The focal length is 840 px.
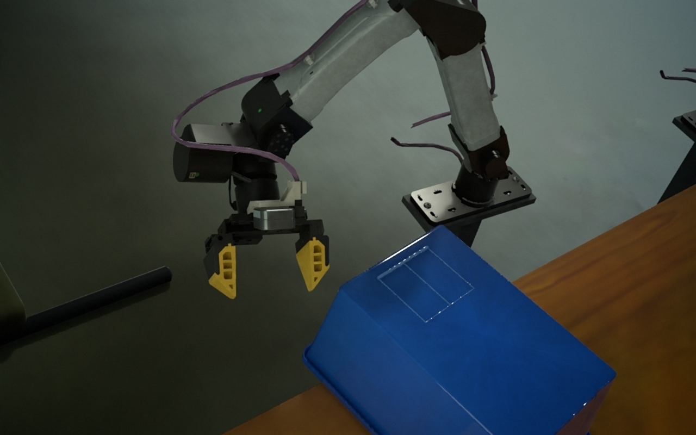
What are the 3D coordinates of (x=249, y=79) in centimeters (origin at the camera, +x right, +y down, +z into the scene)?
(-12.3, -17.2, 105.0)

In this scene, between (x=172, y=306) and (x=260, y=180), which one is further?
(x=172, y=306)

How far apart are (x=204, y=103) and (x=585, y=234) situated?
1.311m

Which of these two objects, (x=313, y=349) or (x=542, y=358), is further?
(x=313, y=349)

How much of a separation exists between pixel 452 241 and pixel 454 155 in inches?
71.34

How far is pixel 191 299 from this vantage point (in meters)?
2.213

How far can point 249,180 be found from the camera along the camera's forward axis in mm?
1054

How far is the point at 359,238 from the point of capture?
2.477m

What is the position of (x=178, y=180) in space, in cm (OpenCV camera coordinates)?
(-21.2, -4.7, 104.8)

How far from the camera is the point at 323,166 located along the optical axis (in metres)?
2.670

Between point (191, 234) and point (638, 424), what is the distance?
1541 mm

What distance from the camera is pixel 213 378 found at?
206.0cm

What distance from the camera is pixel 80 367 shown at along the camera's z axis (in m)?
2.013

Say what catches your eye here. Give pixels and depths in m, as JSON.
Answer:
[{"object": "blue plastic bin", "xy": [502, 371], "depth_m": 0.917}]

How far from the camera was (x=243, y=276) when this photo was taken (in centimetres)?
229.9

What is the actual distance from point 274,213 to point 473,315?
25.7 cm

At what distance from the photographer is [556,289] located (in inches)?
48.06
